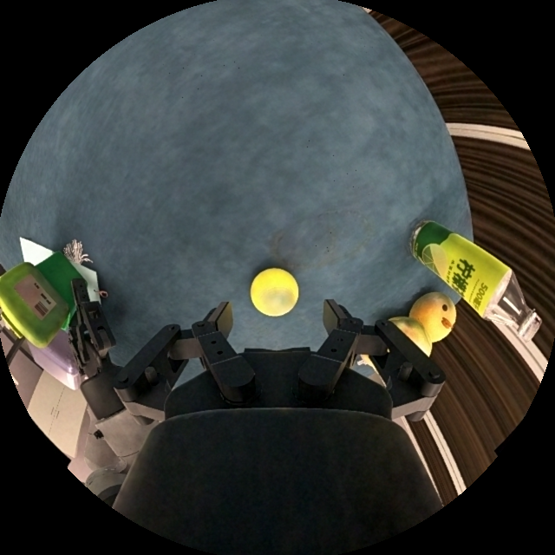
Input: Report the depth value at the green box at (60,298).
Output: About 11.6 cm
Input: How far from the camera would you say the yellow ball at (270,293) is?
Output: About 18.1 cm
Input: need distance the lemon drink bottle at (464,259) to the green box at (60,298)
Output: About 43.5 cm
